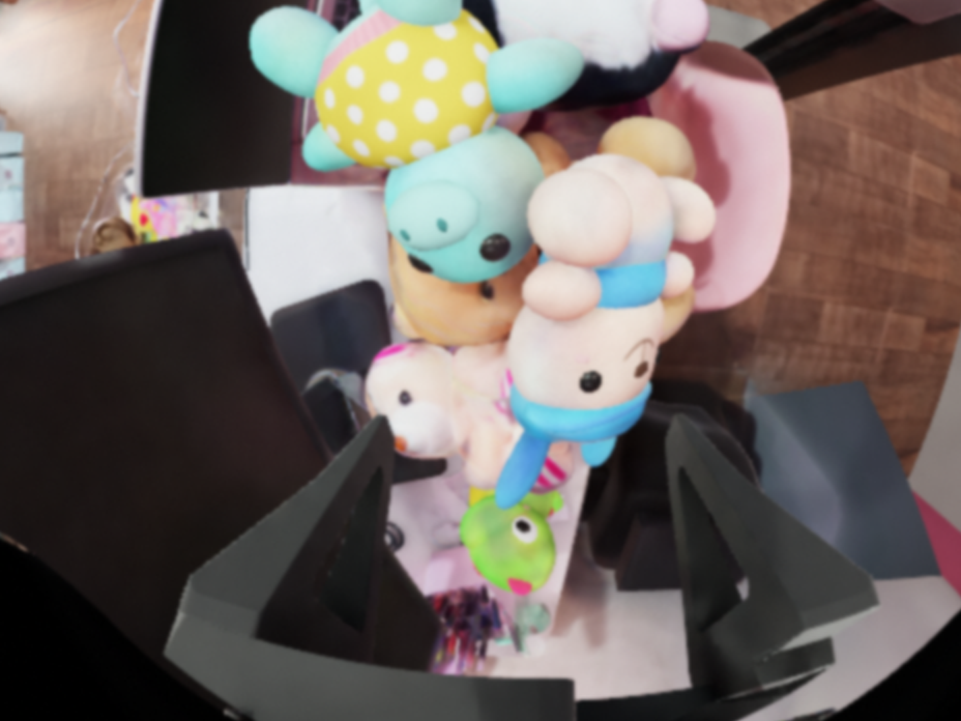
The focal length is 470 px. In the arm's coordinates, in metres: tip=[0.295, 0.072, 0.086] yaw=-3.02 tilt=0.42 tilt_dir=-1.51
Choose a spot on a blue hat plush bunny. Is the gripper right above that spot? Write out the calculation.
Blue hat plush bunny: pixel (571, 339)
Where the gripper would land: (523, 324)
Error right in the picture ≈ 0.023 m
Error up in the picture ≈ -0.003 m
Picture right, in the arm's axes = (cos(yaw), sin(yaw)) = (cos(-3.02), sin(-3.02)) = (-0.993, -0.121)
Picture up, in the arm's axes = (-sin(yaw), cos(yaw)) = (0.121, -0.993)
Move = error right × picture right + error up × picture up = 0.023 × (-0.993, -0.121) + (-0.003) × (0.121, -0.993) = (-0.023, 0.000) m
Target = tip + move = (0.295, 0.072) + (-0.023, 0.000) = (0.272, 0.072) m
Distance to move = √((-0.023)² + 0.000²) = 0.023 m
Lined up (within 0.02 m)? 0.023 ≥ 0.02, so no
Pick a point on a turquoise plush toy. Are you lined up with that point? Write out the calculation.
Turquoise plush toy: pixel (447, 68)
Where the gripper would land: (523, 324)
Error right in the picture ≈ -0.036 m
Error up in the picture ≈ 0.127 m
Picture right, in the arm's axes = (cos(yaw), sin(yaw)) = (cos(-3.02), sin(-3.02)) = (-0.993, -0.121)
Picture up, in the arm's axes = (-sin(yaw), cos(yaw)) = (0.121, -0.993)
Move = error right × picture right + error up × picture up = -0.036 × (-0.993, -0.121) + 0.127 × (0.121, -0.993) = (0.051, -0.122) m
Target = tip + move = (0.295, 0.072) + (0.051, -0.122) = (0.346, -0.050) m
Distance to move = √(0.051² + (-0.122)²) = 0.132 m
Lined up (within 0.02 m)? 0.132 ≥ 0.02, so no
